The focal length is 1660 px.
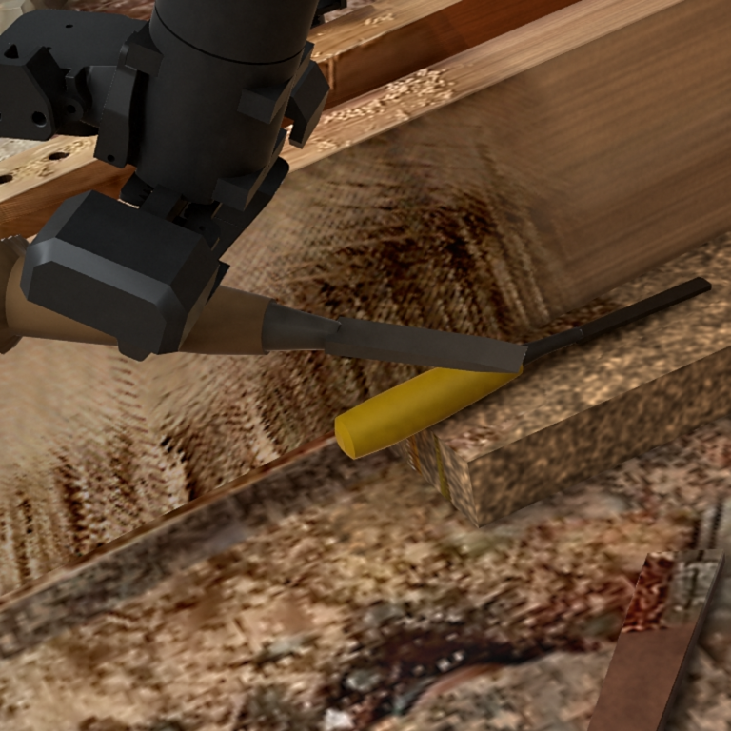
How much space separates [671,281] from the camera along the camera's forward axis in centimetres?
94.5

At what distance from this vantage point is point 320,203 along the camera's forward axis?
0.820 metres

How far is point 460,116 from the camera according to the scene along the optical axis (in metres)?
0.841

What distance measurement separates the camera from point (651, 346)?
35.34 inches

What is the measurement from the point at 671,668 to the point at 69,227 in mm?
352

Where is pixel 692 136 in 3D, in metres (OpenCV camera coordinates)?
(0.183, -0.128, 0.929)

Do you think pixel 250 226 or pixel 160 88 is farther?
pixel 250 226

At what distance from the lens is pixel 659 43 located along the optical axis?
887 mm

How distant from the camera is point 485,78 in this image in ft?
2.786

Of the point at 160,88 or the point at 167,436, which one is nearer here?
the point at 160,88

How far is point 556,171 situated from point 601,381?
0.375ft

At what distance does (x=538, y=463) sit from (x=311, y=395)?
0.404 ft

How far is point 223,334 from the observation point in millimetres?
686

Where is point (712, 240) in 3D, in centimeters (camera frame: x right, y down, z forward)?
(20.3, -7.3, 97.2)

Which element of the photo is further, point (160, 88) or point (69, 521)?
point (69, 521)

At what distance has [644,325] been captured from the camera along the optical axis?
3.002 feet

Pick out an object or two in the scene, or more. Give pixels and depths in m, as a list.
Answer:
- reddish-brown wood scrap (669,599): 0.793 m
- wide chisel (241,317): 0.684 m
- narrow chisel (384,411): 0.853 m

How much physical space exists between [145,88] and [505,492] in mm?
341
